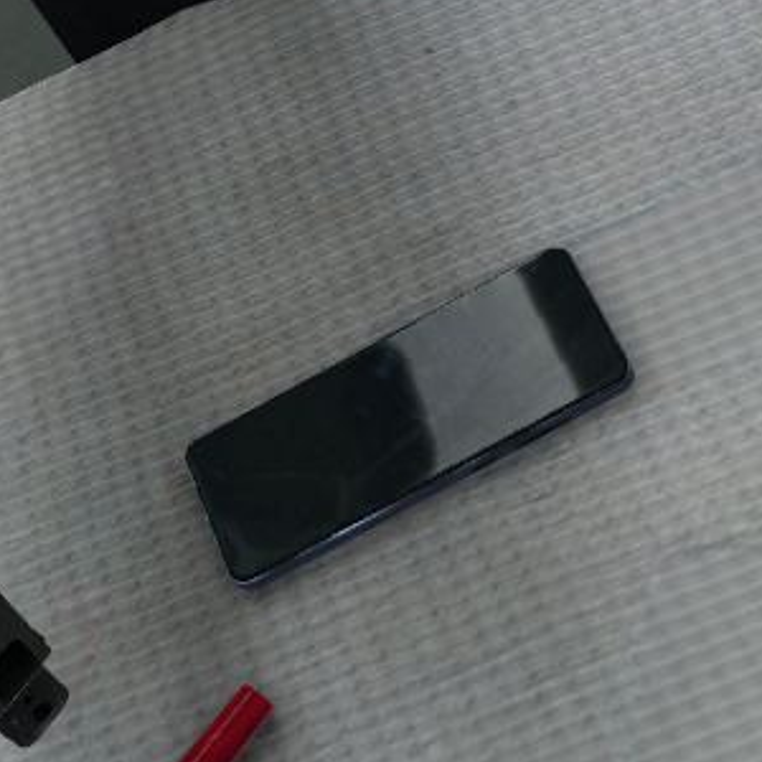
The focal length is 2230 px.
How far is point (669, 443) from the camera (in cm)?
78.7
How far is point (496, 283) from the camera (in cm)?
83.6
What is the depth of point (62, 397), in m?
0.887
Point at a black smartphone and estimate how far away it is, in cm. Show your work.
Location: (278, 473)
Opposite edges: (208, 523), (601, 312)
Size in pixels = √((601 - 208)² + (523 - 312)²) = 446 px
Physical size ≈ 16.5 cm
Depth = focal length · physical size / size in pixels = 2230 · 16.5 / 446 = 82.5 cm
